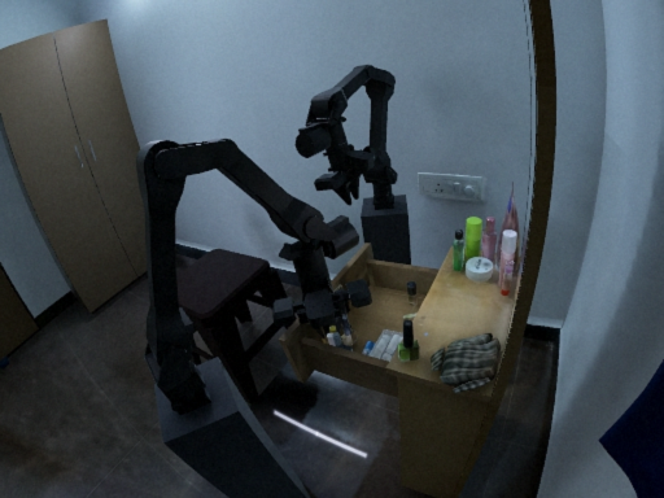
Q1. Is it the checked cloth at (472, 372) or the pink perfume bottle at (490, 249) that's closer to the camera?
1) the pink perfume bottle
2) the checked cloth
A1. 2)

Q2. Guess how far the green bottle at (459, 254) is from the lens.
1) 39.7 in
2) 62.2 in
3) 25.4 in
A2. 3)

Q3. Could you estimate how far the spot at pixel (479, 381) is from the camera?
1) 16.2 in
2) 2.1 in
3) 8.1 in
4) 4.1 in
A3. 1)

Q4. Depth estimate for the spot at pixel (46, 209), please.
1) 32.5 in
2) 57.9 in
A4. 2)

Q5. Ranking the spot at pixel (151, 243) and the spot at pixel (366, 301) by distance from the camera, which comes out farther?
1) the spot at pixel (151, 243)
2) the spot at pixel (366, 301)
A5. 2)

